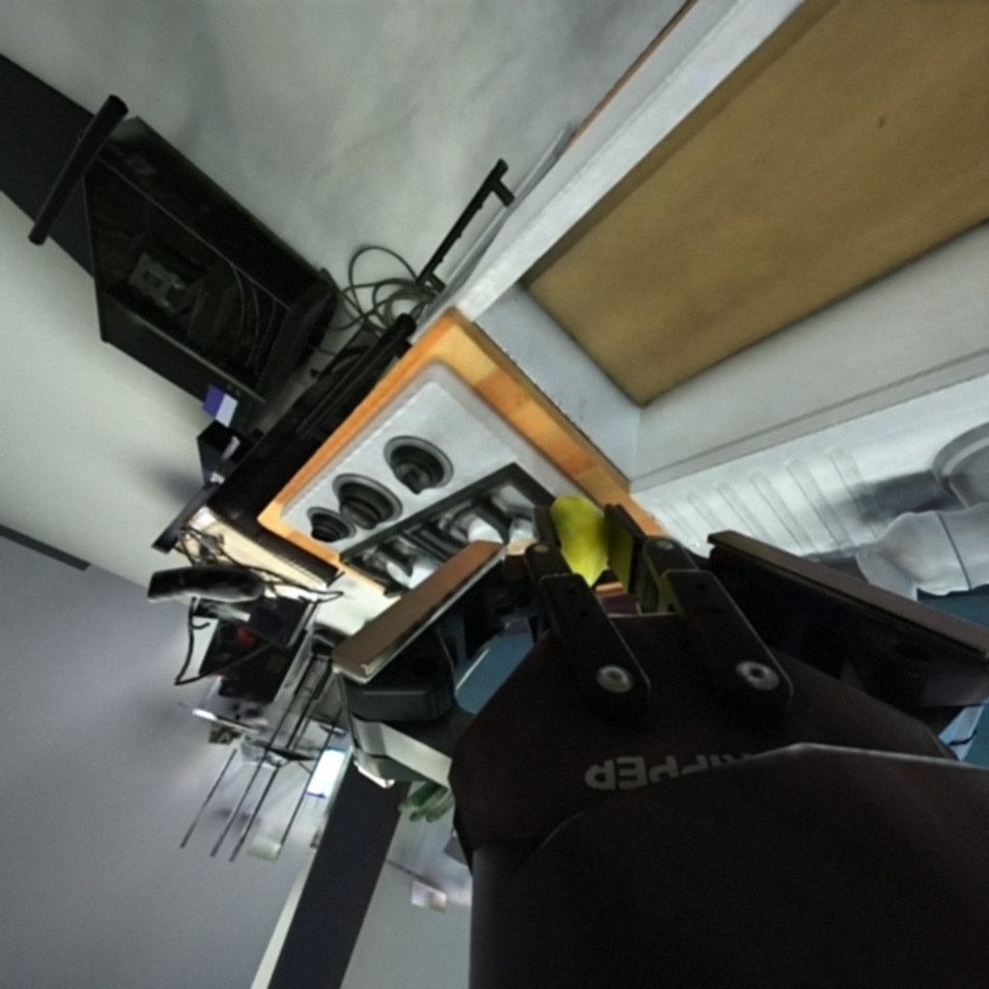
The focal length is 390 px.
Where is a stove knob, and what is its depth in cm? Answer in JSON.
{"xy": [415, 466], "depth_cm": 25.3}
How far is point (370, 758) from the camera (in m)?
0.08
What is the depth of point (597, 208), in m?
0.21
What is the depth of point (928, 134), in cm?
17.2
